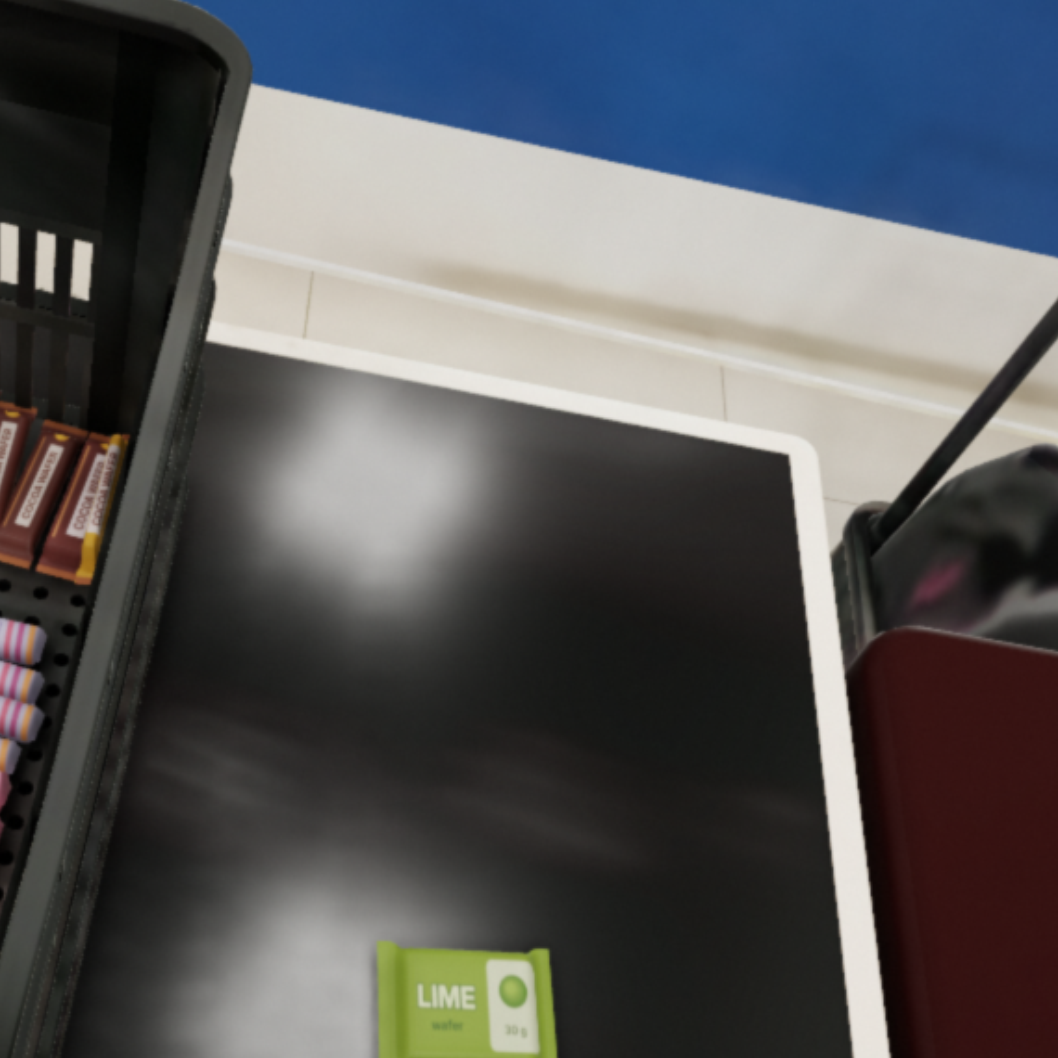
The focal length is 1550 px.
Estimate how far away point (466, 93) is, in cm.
199.5
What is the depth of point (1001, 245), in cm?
213.3
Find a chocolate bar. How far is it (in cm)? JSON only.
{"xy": [2, 435], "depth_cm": 92.0}
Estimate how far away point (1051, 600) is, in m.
1.398
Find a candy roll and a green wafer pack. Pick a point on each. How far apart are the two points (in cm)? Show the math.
Candy roll: pixel (4, 713), depth ≈ 81.7 cm
Green wafer pack: pixel (416, 1023), depth ≈ 79.3 cm
Difference across the image ≈ 26.9 cm
Depth difference = 81.7 - 79.3 = 2.4 cm
Total distance = √(difference across the image² + depth difference²) = √(26.9² + 2.4²) = 27.0 cm
